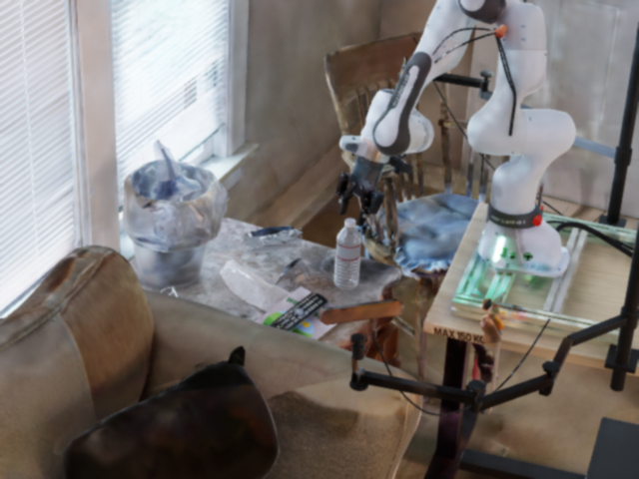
depth of the spot at pixel (x=240, y=214)	5.1 m
the spot at pixel (x=384, y=115) distance from viewpoint	3.8 m
distance from camera to the black remote control @ (x=293, y=318)	3.9 m
the spot at pixel (x=61, y=409) camera depth	3.4 m
estimated depth of the spot at pixel (x=283, y=358)	3.6 m
est. distance the clear water bottle @ (x=344, y=237) to the black remote control @ (x=293, y=318)	0.3 m
distance from camera to the clear water bottle @ (x=344, y=237)	4.1 m
